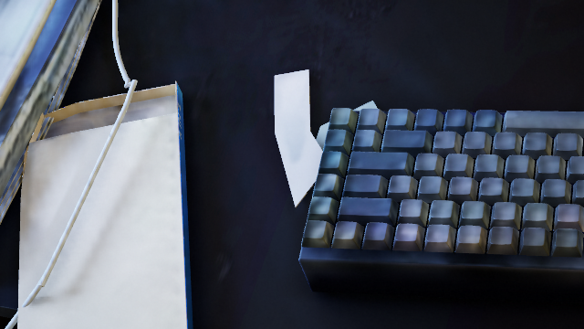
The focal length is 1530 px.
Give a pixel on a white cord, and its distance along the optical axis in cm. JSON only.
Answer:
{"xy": [59, 246], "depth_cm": 99.3}

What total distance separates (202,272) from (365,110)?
150 millimetres

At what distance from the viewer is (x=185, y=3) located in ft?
3.66

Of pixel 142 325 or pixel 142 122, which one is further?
pixel 142 122

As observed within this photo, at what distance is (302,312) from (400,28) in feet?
0.73

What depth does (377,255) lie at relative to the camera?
91.7 centimetres

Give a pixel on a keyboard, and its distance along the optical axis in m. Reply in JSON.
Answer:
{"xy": [483, 175], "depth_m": 0.939}

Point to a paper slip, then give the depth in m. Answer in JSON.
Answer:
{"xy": [288, 93], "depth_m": 1.049}

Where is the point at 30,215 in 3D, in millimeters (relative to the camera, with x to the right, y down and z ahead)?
(-176, 34, 1026)

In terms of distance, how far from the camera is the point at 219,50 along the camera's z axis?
108.6 cm

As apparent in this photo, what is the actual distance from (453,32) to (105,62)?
252 millimetres

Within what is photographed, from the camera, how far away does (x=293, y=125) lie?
1033 millimetres

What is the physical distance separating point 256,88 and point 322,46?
0.06m

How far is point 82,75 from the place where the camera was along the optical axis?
1.10 m

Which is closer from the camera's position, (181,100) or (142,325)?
(142,325)

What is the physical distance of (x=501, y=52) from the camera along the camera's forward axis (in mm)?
1033

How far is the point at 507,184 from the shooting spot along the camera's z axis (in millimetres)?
934

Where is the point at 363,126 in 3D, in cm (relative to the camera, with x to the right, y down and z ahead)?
(4.6, -2.4, 98.3)

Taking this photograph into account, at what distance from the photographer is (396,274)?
3.027 ft

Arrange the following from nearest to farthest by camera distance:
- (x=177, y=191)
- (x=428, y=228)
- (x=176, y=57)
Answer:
(x=428, y=228) → (x=177, y=191) → (x=176, y=57)
